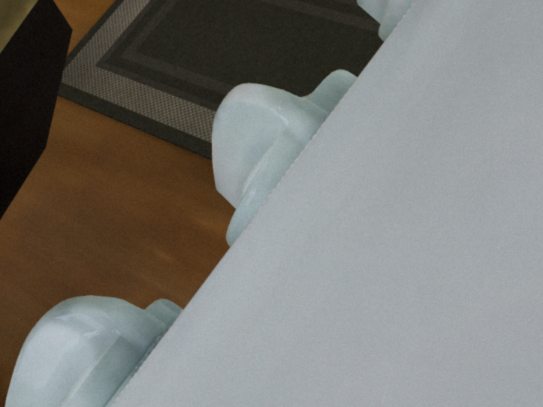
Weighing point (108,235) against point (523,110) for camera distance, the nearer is point (523,110).
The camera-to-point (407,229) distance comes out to 0.098m.
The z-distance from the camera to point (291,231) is 0.103m.
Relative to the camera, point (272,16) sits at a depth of 1.457m.
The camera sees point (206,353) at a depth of 0.096m.
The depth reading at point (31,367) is 0.154m.
